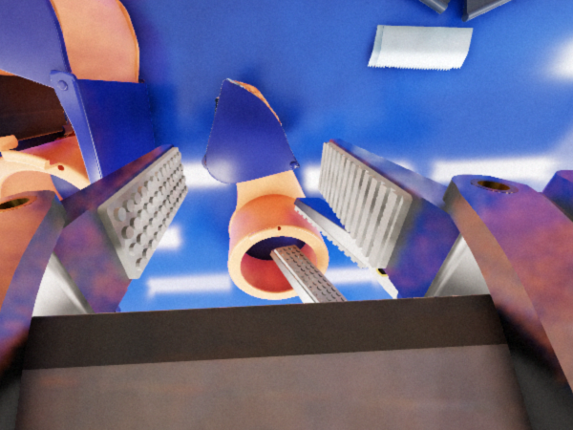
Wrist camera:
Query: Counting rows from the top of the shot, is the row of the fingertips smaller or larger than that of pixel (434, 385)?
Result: The row number is smaller for the fingertips.
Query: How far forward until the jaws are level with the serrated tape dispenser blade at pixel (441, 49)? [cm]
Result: 5.9 cm.
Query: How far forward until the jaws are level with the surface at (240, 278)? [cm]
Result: 1.6 cm.
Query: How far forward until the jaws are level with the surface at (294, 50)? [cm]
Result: 6.5 cm.
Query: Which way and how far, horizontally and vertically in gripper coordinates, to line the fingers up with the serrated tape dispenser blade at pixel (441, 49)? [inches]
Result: The in-plane displacement from the gripper axis to the serrated tape dispenser blade at pixel (441, 49) amounts to 4.6 in right and 2.0 in up.
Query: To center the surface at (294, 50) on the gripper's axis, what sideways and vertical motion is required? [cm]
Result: The in-plane displacement from the gripper axis to the surface at (294, 50) amounts to 2.7 cm right and 5.1 cm up.
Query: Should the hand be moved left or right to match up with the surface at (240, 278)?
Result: Left.
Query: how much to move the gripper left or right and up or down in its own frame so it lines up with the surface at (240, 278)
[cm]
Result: Aligning the claw with the surface at (240, 278) in the gripper frame takes 1.0 cm left and 9.3 cm down.
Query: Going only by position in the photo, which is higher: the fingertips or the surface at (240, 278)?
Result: The fingertips are higher in the photo.
